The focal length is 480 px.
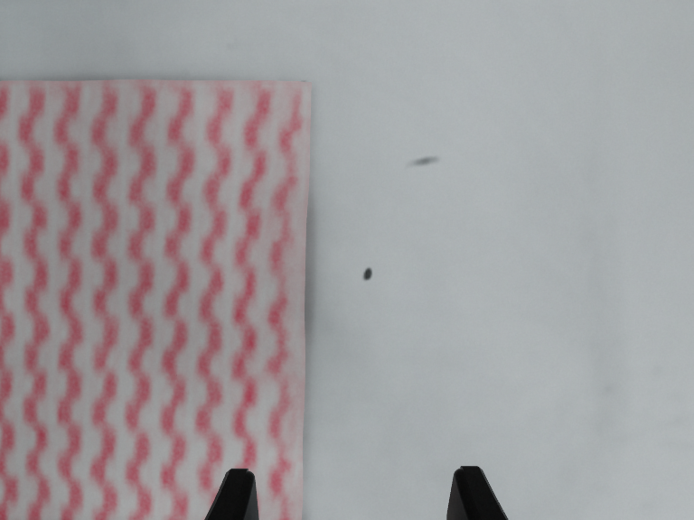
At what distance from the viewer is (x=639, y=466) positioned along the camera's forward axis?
18.9 centimetres

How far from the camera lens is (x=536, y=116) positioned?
187 mm

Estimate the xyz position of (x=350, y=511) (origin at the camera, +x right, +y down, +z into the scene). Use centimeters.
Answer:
(0.1, 10.4, 19.8)

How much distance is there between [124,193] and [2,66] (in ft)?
0.25

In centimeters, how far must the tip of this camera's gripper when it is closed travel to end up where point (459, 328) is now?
9.2

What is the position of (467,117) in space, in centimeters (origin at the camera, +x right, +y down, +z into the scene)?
(4.8, -5.6, 18.9)

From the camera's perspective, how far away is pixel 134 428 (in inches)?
7.89

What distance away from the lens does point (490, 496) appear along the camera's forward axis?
0.10m

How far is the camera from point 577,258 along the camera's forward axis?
0.617 feet

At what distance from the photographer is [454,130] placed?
19.0 cm

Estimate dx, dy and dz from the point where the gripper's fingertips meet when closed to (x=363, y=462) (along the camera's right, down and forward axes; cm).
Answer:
(0.5, 2.7, 8.0)

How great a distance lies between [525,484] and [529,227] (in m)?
0.10

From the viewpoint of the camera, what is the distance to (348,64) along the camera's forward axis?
0.629 feet

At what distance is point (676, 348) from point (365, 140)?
14.7cm

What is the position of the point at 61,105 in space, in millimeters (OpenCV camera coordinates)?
(-118, -64, 198)

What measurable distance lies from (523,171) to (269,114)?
10.4 cm

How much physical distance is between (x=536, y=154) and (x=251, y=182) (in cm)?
11.4

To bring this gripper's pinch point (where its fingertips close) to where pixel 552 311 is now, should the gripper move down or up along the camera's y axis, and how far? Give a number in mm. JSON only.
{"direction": "up", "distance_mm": 36}

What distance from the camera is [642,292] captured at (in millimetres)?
187

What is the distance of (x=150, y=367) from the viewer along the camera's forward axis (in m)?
0.20

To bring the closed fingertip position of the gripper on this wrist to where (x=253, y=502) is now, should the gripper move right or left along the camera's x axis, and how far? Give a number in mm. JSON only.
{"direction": "left", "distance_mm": 24}

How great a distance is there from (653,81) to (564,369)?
11.7 cm
